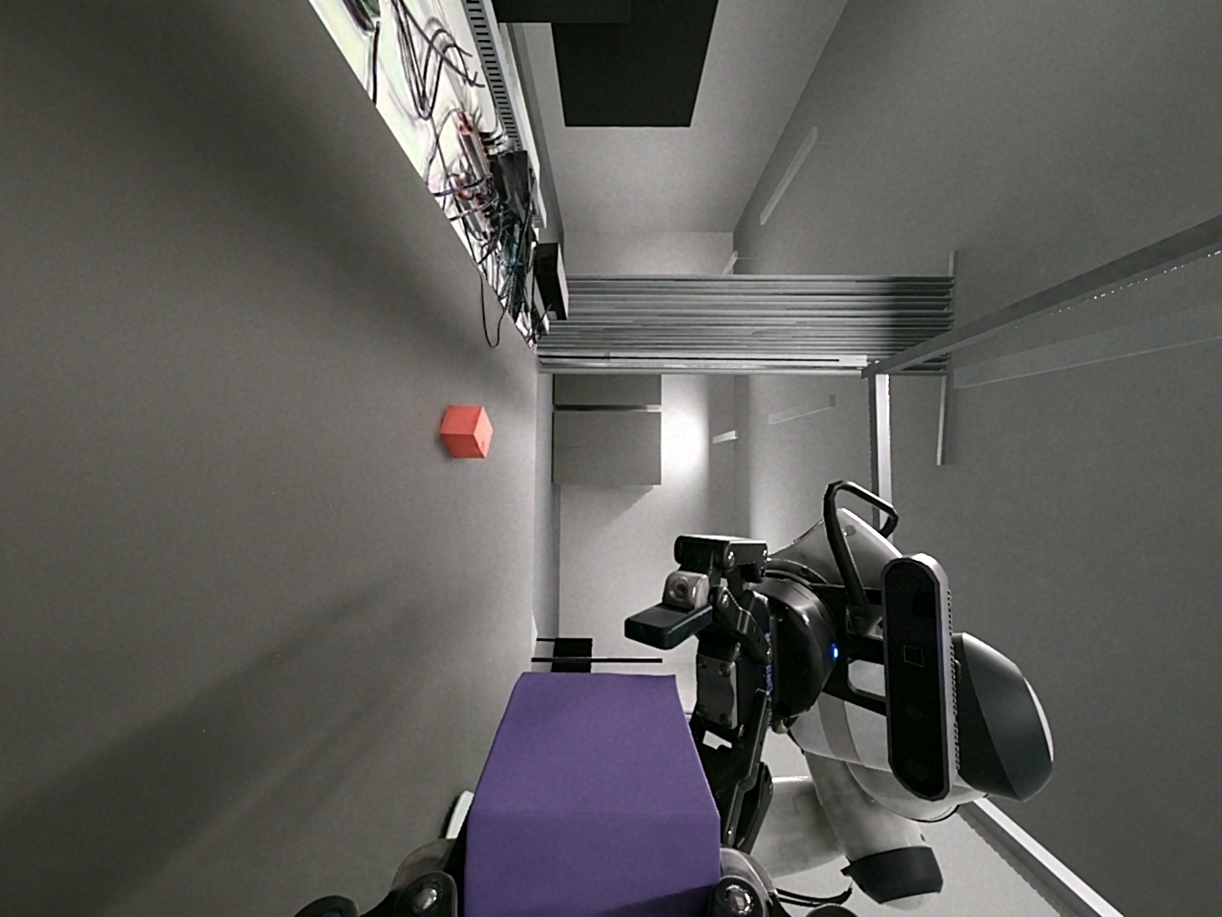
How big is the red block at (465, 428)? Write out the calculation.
True span ≈ 8.5 cm
Edges: (464, 458), (466, 406)
Span in the image = √((466 − 464)² + (458 − 406)²) = 52 px
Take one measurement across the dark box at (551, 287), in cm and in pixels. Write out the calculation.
True span ≈ 25.2 cm
Edges: (543, 242), (557, 319)
Span in the image = √((557 − 543)² + (319 − 242)²) = 78 px
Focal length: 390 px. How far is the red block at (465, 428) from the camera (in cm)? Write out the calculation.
Distance from the camera = focal length × true span ÷ span in the image = 390 × 8.5 ÷ 52 = 63.8 cm
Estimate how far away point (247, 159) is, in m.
0.281
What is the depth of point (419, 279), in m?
0.530
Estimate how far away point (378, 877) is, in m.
0.446
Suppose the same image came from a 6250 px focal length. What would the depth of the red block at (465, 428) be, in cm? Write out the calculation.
Distance from the camera = focal length × true span ÷ span in the image = 6250 × 8.5 ÷ 52 = 1021.6 cm
